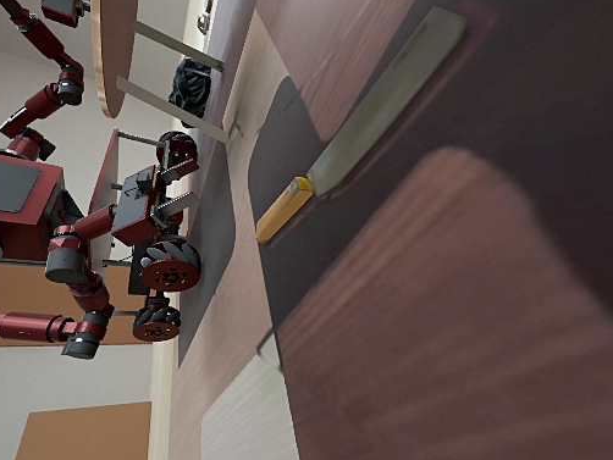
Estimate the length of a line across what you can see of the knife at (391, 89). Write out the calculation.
Actual span ≈ 29.8 cm
Endpoints: (275, 232), (454, 13)
Apparent span = √((454 − 275)² + (232 − 13)²) = 283 px
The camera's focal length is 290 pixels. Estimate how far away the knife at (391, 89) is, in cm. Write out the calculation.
Depth = focal length × actual span / apparent span = 290 × 29.8 / 283 = 30.5 cm
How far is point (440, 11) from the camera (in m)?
0.213
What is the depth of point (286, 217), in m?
0.409
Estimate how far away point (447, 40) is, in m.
0.204
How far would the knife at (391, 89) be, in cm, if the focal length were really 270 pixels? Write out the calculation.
Depth = focal length × actual span / apparent span = 270 × 29.8 / 283 = 28.4 cm
